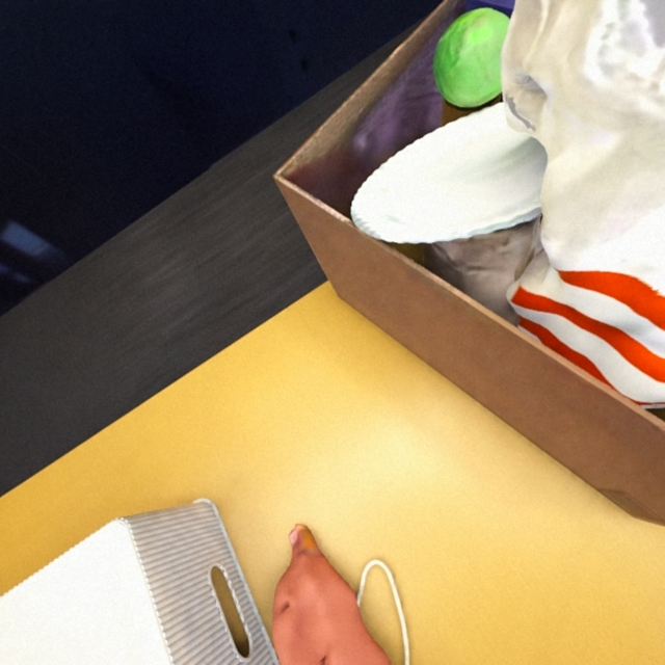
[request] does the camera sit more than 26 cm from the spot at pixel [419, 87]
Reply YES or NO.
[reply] YES.
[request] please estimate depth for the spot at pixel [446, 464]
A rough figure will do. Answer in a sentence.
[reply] From the viewpoint of this photo, the spot at pixel [446, 464] is 49 cm away.
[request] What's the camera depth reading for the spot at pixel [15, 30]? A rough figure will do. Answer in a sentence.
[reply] The spot at pixel [15, 30] is at a depth of 117 cm.
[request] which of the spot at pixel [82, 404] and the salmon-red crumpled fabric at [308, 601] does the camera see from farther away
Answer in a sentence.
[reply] Between the spot at pixel [82, 404] and the salmon-red crumpled fabric at [308, 601], the greater distance from the camera belongs to the spot at pixel [82, 404].
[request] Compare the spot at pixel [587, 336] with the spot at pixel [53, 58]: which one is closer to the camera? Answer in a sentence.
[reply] Of the spot at pixel [587, 336] and the spot at pixel [53, 58], the shallower in depth is the spot at pixel [587, 336].
